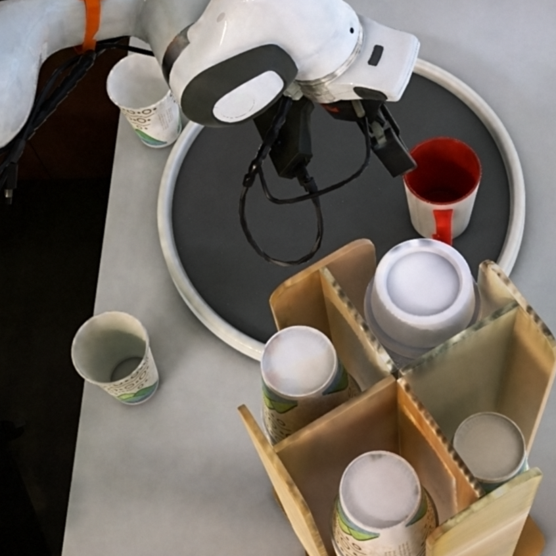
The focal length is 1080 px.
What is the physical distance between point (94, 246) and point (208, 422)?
3.885 feet

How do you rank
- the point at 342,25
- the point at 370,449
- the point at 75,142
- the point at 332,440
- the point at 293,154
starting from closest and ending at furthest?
the point at 332,440 < the point at 370,449 < the point at 342,25 < the point at 293,154 < the point at 75,142

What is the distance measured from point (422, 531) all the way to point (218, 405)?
49.8cm

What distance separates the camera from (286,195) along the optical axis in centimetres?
137.2

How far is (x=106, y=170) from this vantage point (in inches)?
91.12

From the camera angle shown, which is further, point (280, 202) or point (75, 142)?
point (75, 142)

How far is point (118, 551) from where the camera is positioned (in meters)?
1.23

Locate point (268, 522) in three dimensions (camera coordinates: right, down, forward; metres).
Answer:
(-0.011, 0.274, 1.224)

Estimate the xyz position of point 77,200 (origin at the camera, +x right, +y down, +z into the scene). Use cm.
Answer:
(-45.4, -17.6, 245.2)

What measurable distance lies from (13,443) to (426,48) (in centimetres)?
124.0

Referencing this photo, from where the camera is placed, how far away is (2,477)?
83.10 inches

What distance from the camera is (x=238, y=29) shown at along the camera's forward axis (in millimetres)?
936

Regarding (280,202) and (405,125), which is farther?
(405,125)

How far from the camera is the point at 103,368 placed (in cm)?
129.4

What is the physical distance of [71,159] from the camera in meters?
2.28

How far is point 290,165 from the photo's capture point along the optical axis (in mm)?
1059

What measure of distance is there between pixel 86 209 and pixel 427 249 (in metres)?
1.69
